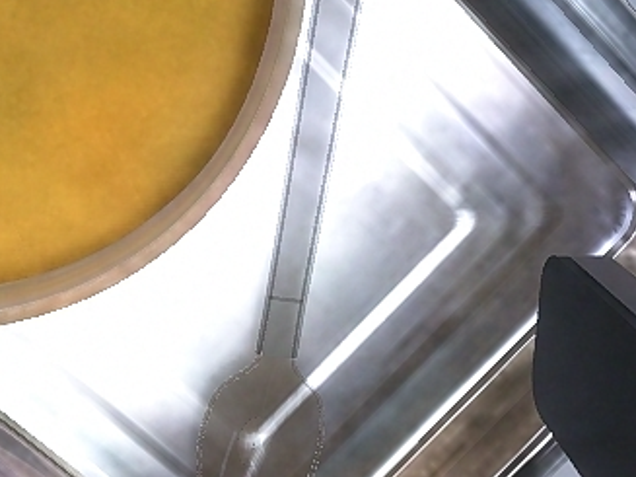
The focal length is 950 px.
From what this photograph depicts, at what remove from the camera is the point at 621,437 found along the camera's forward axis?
4.10 inches

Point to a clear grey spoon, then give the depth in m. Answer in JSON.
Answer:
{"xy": [281, 400], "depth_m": 0.224}

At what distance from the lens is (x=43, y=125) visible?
0.511 ft

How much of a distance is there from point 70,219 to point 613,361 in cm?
9.2

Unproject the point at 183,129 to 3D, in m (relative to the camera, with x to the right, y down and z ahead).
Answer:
(-0.023, -0.018, 0.159)

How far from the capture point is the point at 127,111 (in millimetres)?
157

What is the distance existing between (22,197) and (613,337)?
0.10 meters

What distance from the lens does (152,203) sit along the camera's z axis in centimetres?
16.2

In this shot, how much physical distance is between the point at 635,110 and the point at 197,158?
105 mm

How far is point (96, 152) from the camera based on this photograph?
0.517ft

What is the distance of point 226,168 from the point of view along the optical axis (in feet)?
0.50

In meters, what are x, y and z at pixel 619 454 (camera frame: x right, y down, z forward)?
(0.031, 0.022, 0.105)

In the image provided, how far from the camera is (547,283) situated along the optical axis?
0.410 ft

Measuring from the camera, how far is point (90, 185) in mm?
160
